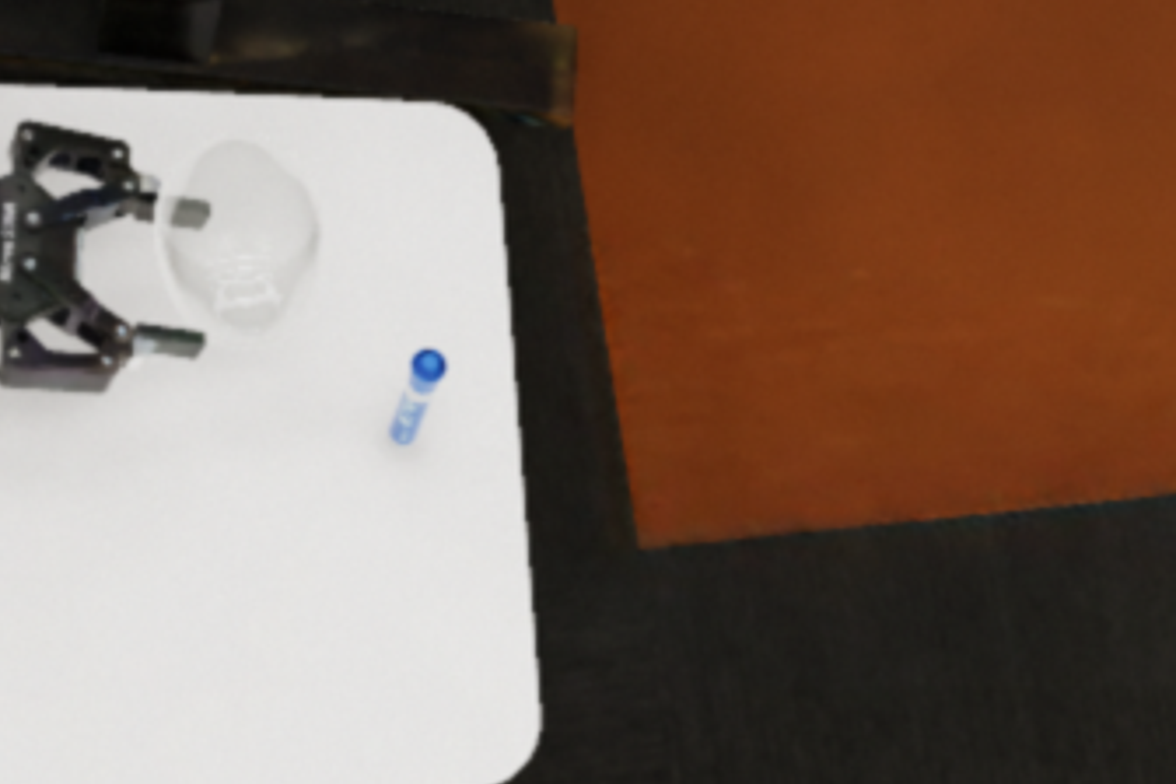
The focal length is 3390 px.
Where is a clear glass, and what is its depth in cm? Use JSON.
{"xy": [257, 295], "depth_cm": 171.1}
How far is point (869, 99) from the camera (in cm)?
269.9
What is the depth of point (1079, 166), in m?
2.728
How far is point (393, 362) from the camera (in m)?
1.888
